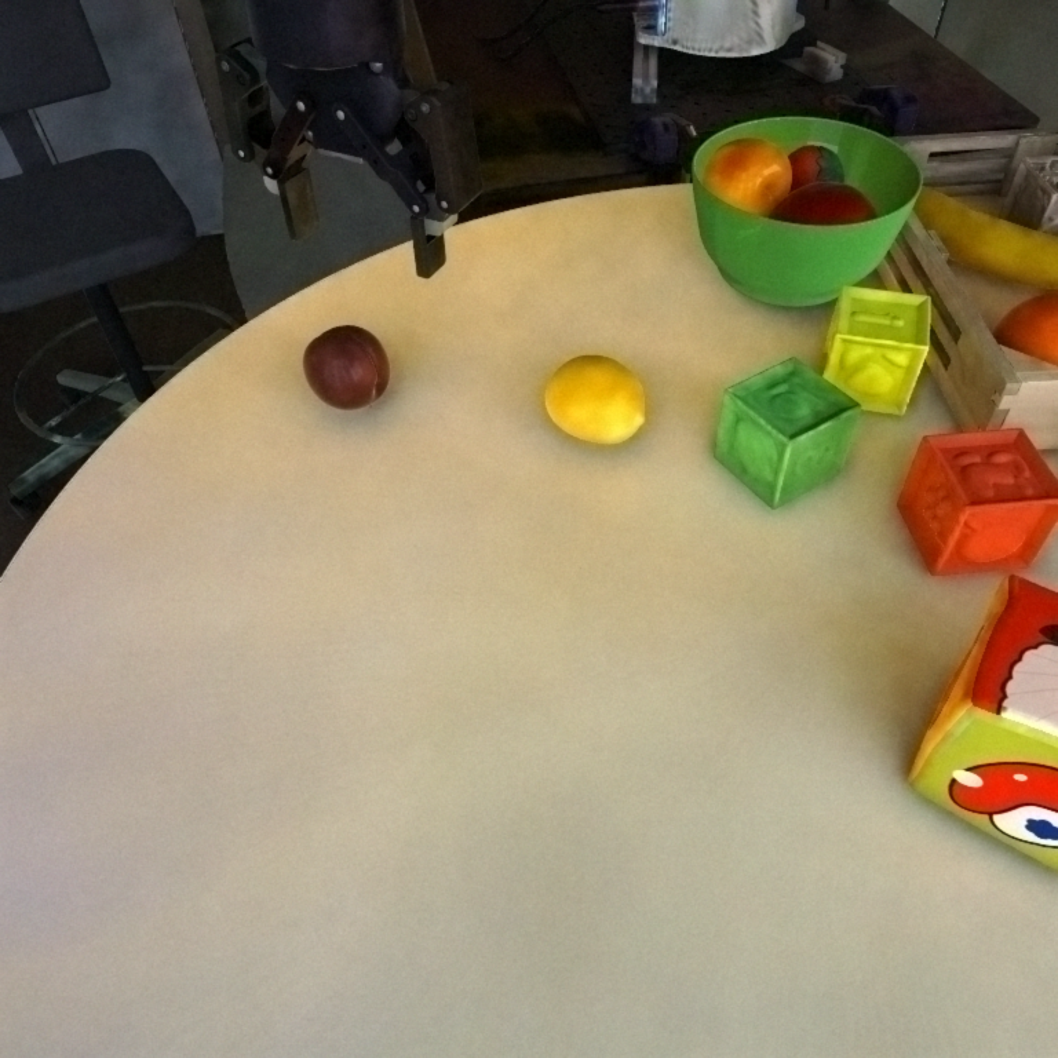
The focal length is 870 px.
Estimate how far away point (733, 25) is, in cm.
89.1
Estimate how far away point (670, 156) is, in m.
0.814
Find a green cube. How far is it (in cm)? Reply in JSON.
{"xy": [769, 418], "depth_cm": 48.1}
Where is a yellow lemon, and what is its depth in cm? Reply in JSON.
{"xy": [588, 398], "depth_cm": 50.6}
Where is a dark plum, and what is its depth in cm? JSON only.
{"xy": [338, 375], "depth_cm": 53.6}
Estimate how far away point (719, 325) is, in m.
0.621
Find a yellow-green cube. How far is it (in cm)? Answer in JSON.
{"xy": [860, 335], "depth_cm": 52.5}
